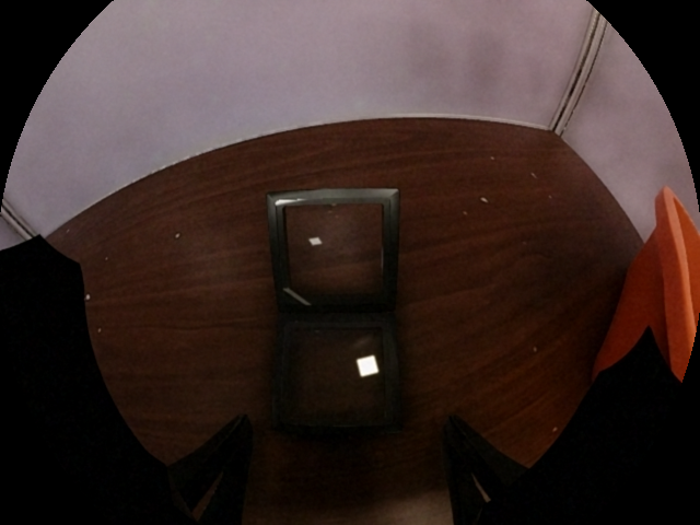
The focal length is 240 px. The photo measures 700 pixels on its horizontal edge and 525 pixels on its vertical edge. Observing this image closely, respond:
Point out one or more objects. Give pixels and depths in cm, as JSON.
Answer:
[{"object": "small black display box", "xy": [354, 253], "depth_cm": 12.6}]

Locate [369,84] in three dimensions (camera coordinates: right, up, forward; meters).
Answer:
(0.025, 0.235, 0.262)

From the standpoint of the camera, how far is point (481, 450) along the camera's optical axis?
2.36 inches

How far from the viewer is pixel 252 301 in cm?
15.0

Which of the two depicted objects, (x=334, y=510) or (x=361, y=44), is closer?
(x=334, y=510)

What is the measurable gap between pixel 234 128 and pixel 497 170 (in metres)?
0.33

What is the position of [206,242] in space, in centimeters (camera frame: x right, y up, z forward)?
(-11.8, 1.7, 17.5)

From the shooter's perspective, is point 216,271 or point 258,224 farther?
point 258,224

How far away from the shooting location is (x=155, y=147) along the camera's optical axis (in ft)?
0.80

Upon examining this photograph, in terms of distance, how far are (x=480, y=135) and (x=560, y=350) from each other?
0.27m

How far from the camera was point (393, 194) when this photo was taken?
0.12 metres

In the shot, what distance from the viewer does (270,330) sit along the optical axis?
140mm

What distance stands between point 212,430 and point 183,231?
6.46 inches

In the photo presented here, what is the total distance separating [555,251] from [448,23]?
0.30 meters

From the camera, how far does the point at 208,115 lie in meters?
0.24

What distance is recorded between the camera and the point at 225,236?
0.18m

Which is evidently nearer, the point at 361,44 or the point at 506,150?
the point at 361,44

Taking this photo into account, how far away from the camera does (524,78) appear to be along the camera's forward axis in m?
0.25
